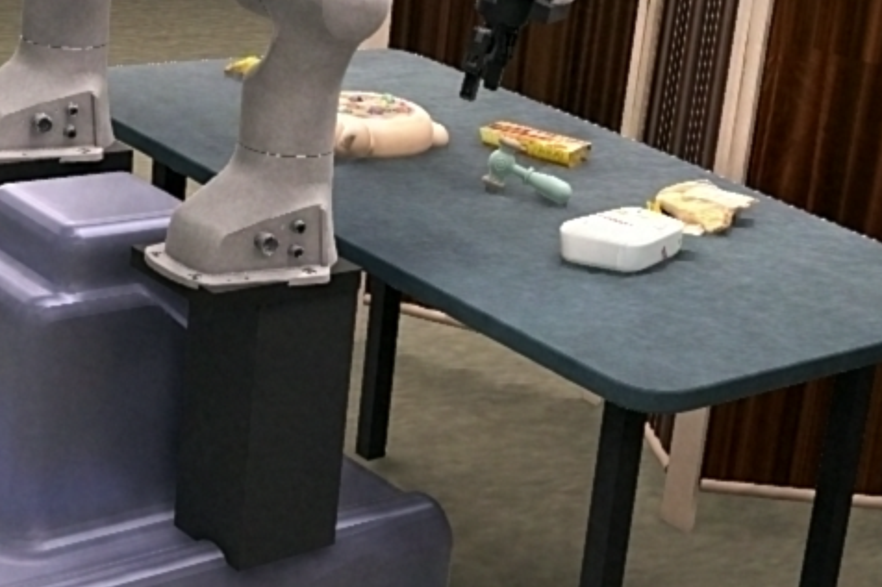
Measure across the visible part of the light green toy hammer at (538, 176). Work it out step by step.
Actual size: about 12.1 cm
Edges: (489, 158), (570, 188)
Size in the image = sqrt((570 - 489)^2 + (188 - 158)^2) = 86 px
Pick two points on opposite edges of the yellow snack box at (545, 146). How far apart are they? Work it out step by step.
Actual size: about 16.7 cm
Edges: (480, 130), (589, 158)
Size in the image = sqrt((589 - 480)^2 + (158 - 130)^2) = 113 px
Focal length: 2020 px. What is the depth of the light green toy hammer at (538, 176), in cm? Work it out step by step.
Distance from the camera = focal length * actual size / size in the image = 2020 * 12.1 / 86 = 284.2 cm
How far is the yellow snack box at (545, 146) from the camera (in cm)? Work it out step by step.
Distance from the camera = focal length * actual size / size in the image = 2020 * 16.7 / 113 = 298.5 cm
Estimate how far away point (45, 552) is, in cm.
238.9
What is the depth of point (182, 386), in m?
2.487
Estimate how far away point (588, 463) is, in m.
3.745
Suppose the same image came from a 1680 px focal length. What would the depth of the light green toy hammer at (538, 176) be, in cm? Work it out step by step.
Distance from the camera = focal length * actual size / size in the image = 1680 * 12.1 / 86 = 236.4 cm
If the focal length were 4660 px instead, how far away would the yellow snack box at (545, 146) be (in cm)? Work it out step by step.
Distance from the camera = focal length * actual size / size in the image = 4660 * 16.7 / 113 = 688.7 cm
